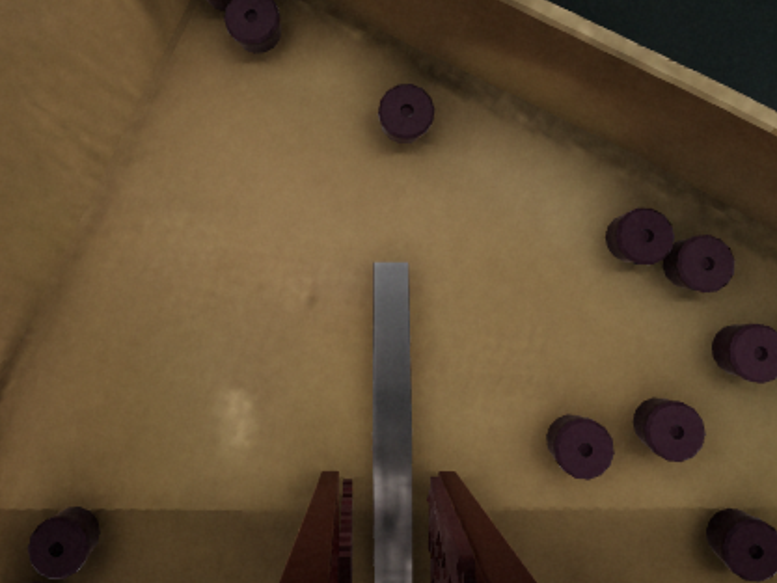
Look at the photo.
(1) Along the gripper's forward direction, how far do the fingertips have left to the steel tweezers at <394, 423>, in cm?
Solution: 0.6 cm
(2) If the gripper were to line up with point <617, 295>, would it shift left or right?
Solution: Right
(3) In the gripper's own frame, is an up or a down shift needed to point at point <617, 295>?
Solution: Up
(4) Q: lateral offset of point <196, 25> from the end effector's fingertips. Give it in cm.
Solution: 4.7 cm left
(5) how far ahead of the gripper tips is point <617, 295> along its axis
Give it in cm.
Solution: 0.8 cm
